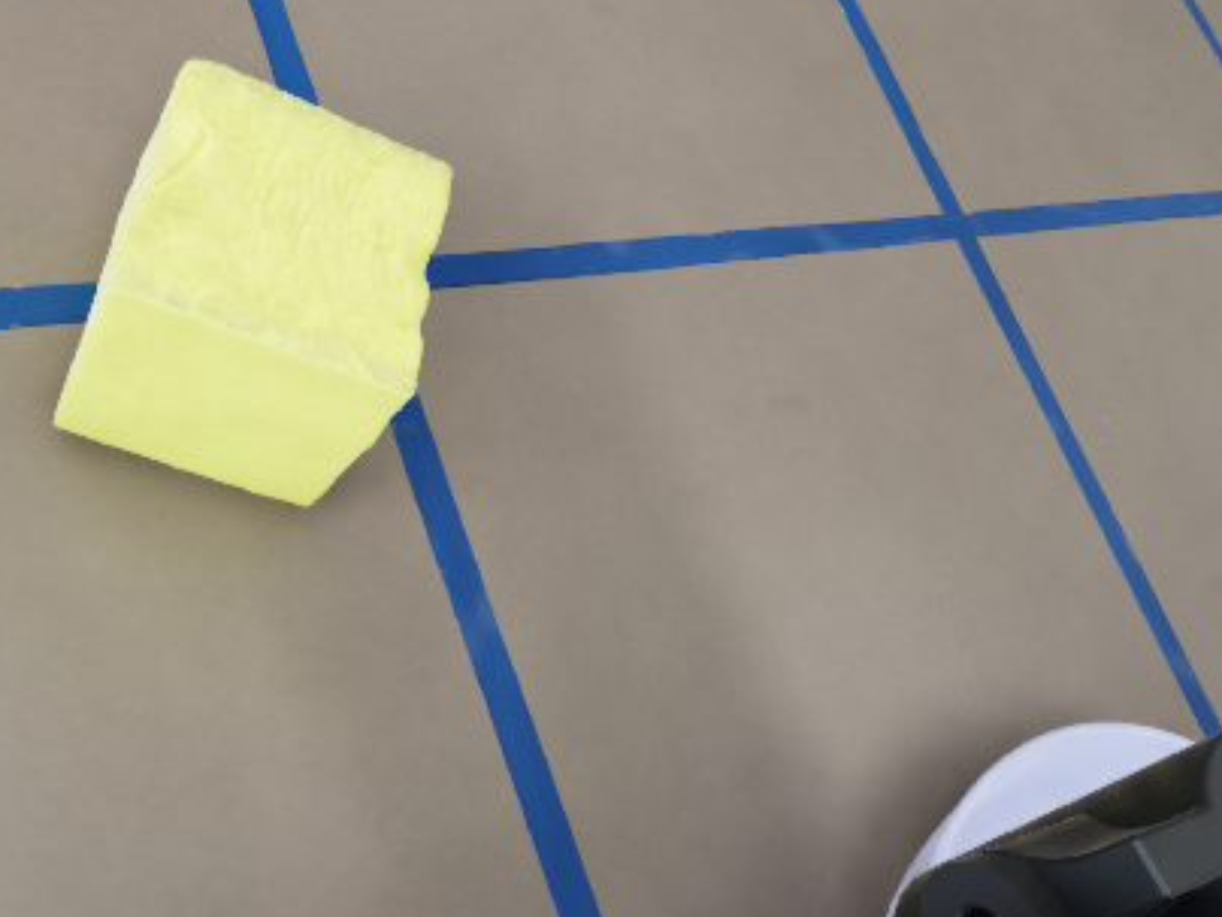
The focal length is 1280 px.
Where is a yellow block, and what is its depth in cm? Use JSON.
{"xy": [279, 373], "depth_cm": 24.4}
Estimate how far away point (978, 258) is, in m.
0.446
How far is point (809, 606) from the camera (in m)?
0.347
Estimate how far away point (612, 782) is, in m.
0.298
